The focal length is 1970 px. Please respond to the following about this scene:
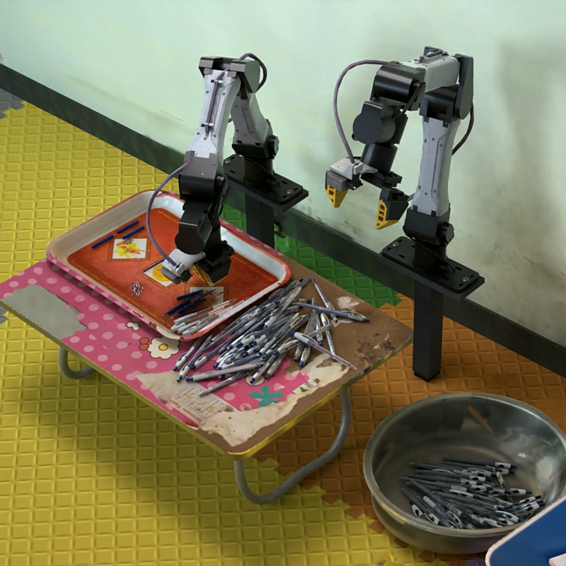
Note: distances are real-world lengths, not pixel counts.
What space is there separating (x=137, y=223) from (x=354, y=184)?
74.6 cm

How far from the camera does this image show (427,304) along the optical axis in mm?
3926

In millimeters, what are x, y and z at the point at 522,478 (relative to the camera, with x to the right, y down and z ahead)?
(463, 377, 3810)

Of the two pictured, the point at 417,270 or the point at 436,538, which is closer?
the point at 436,538

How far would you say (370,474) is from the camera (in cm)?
369.2

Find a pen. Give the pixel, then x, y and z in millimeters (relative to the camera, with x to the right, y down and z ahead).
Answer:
[356, 316], at (142, 64, 3780)

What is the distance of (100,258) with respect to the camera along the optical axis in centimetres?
395.6

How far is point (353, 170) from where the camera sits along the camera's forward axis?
3.417 metres

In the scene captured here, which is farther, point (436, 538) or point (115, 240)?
point (115, 240)

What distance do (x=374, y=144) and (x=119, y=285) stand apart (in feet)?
2.242

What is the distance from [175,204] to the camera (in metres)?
4.069

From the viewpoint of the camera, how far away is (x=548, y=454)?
3.779 meters

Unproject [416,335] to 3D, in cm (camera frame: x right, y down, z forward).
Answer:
(27.0, 10.6, 399.8)

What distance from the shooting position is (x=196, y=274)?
153.85 inches

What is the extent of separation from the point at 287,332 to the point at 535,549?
680 mm

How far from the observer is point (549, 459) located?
3772 mm

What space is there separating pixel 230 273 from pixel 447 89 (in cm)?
58.4
